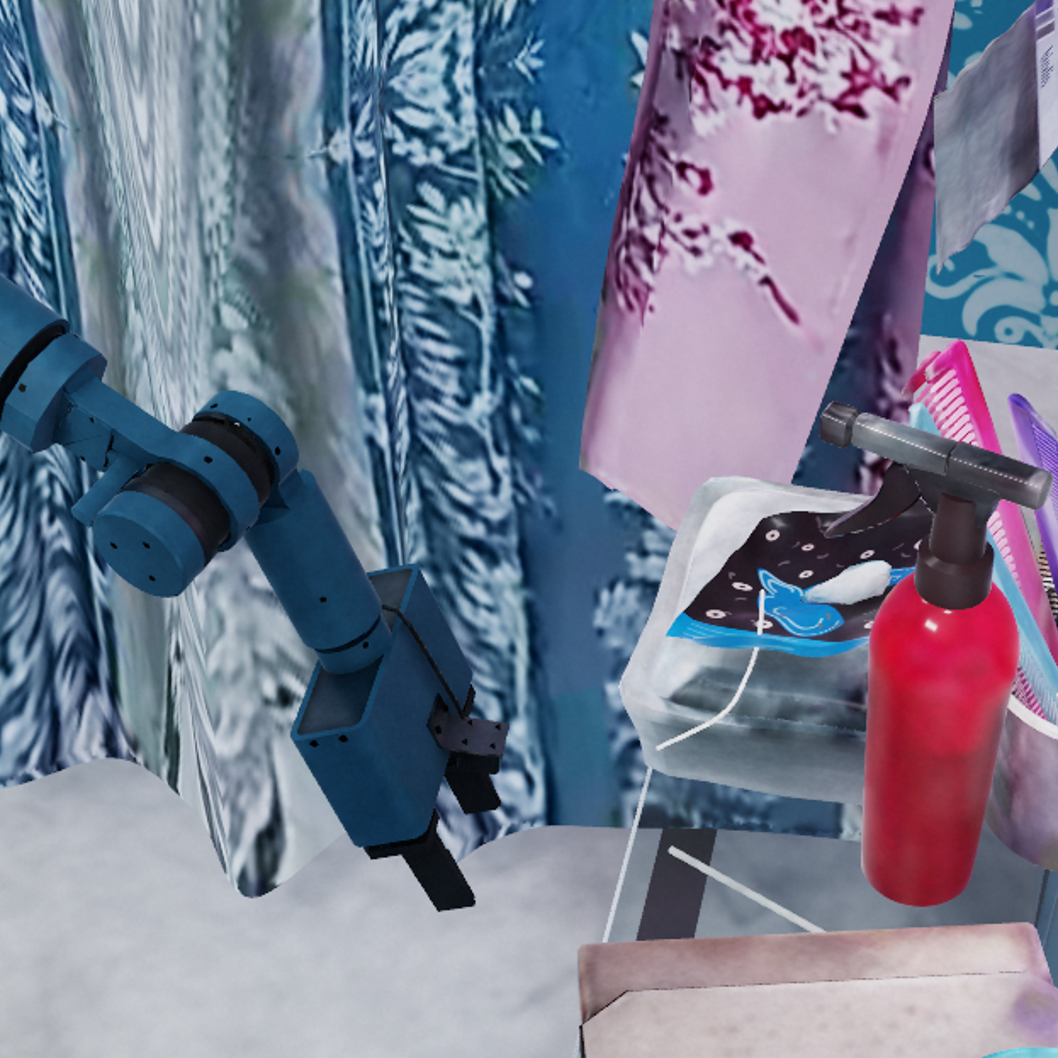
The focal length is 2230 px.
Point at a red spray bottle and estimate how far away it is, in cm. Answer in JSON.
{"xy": [912, 695], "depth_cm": 84.6}
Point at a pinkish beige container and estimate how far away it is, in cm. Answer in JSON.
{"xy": [875, 1009], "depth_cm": 84.2}
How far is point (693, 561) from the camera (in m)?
1.018
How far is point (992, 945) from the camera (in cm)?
88.1
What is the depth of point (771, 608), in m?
0.983
